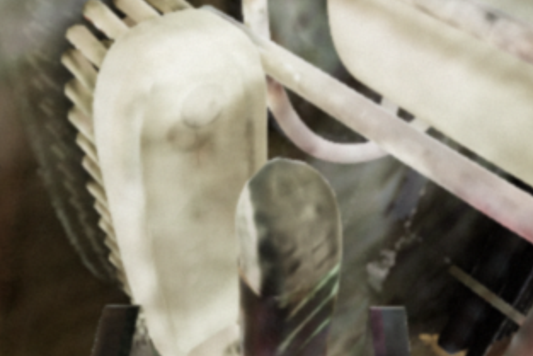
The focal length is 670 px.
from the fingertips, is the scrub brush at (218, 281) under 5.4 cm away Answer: yep
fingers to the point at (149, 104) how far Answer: 4.9 cm
